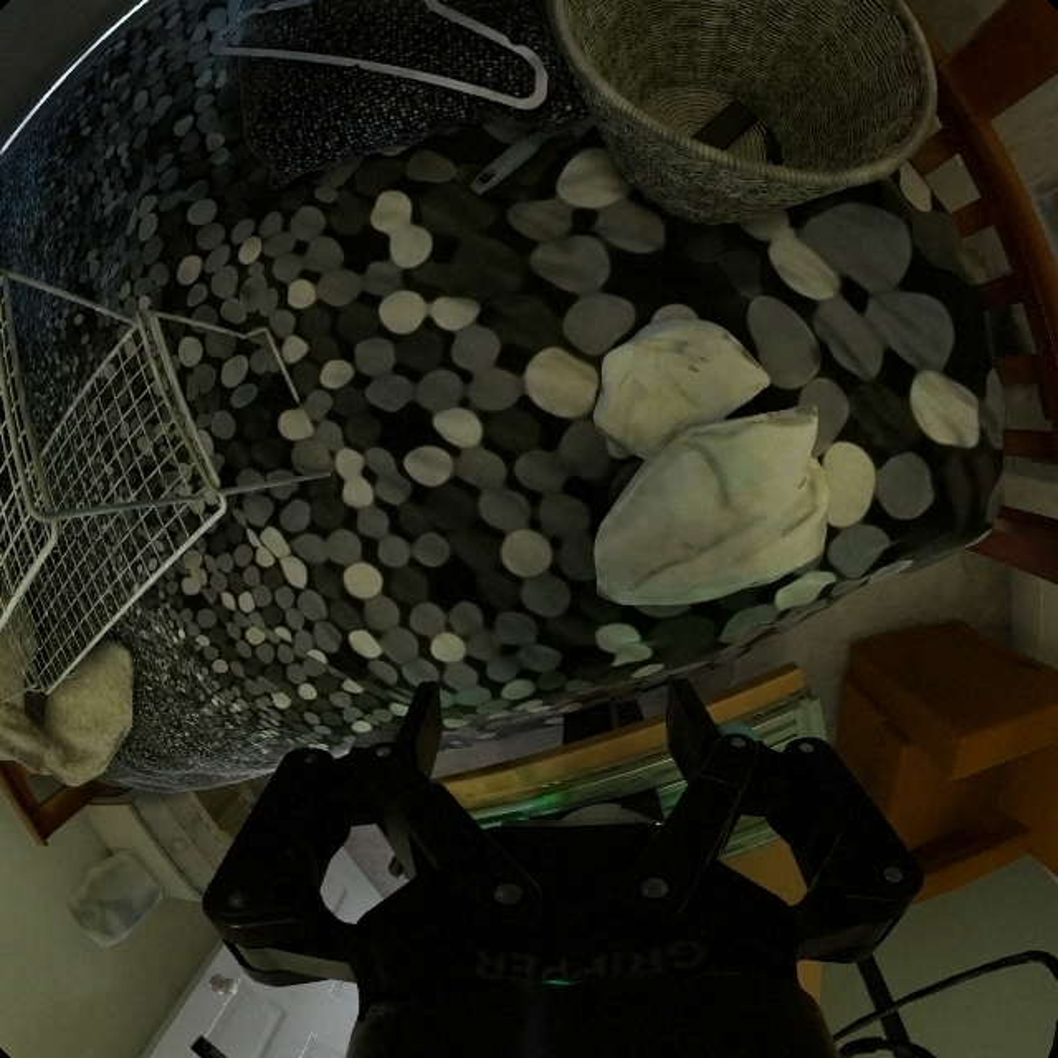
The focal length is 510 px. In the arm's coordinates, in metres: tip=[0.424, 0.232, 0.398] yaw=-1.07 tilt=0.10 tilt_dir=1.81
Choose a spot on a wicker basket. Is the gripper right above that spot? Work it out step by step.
Wicker basket: at (645, 144)
Where the gripper would land: (571, 515)
Gap right in the image ≈ 0.053 m
Gap up in the image ≈ 0.291 m
Image right, in the arm's axes = (cos(yaw), sin(yaw)) = (cos(-1.07), sin(-1.07)) = (0.480, -0.877)
Image up, in the arm's axes = (-sin(yaw), cos(yaw)) = (0.877, 0.480)
Move = gap right × image right + gap up × image up = 0.053 × (0.480, -0.877) + 0.291 × (0.877, 0.480) = (0.281, 0.093) m
New position = tip + move = (0.424, 0.232) + (0.281, 0.093) = (0.705, 0.325) m
Length of the move = √(0.281² + 0.093²) = 0.296 m
Lined up (within 0.02 m)? 0.296 ≥ 0.02, so no
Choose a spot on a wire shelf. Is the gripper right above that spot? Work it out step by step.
Wire shelf: at (85, 511)
Where the gripper would land: (571, 515)
Gap right in the image ≈ -0.311 m
Gap up in the image ≈ 0.053 m
Image right, in the arm's axes = (cos(yaw), sin(yaw)) = (cos(-1.07), sin(-1.07)) = (0.480, -0.877)
Image up, in the arm's axes = (-sin(yaw), cos(yaw)) = (0.877, 0.480)
Move = gap right × image right + gap up × image up = -0.311 × (0.480, -0.877) + 0.053 × (0.877, 0.480) = (-0.103, 0.298) m
New position = tip + move = (0.424, 0.232) + (-0.103, 0.298) = (0.321, 0.530) m
Length of the move = √((-0.103)² + 0.298²) = 0.315 m
Lined up (within 0.02 m)? 0.315 ≥ 0.02, so no
